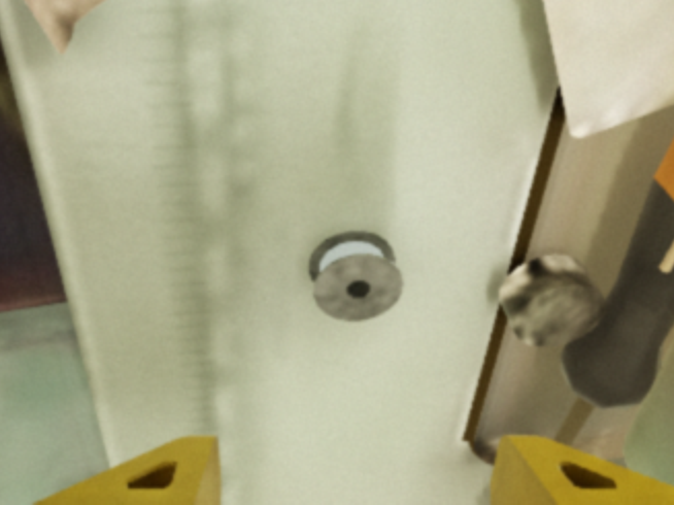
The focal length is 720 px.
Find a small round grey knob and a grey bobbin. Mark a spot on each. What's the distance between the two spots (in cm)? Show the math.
Small round grey knob: pixel (561, 291), depth ≈ 17.2 cm
Grey bobbin: pixel (341, 289), depth ≈ 17.0 cm
Gap across the image ≈ 5.3 cm
Depth gap = 17.2 - 17.0 = 0.2 cm
Straight-line distance = √(gap across the image² + depth gap²) = √(5.3² + 0.2²) = 5.3 cm
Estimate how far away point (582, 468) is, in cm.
8.8
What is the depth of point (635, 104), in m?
0.140
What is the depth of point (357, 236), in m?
0.171
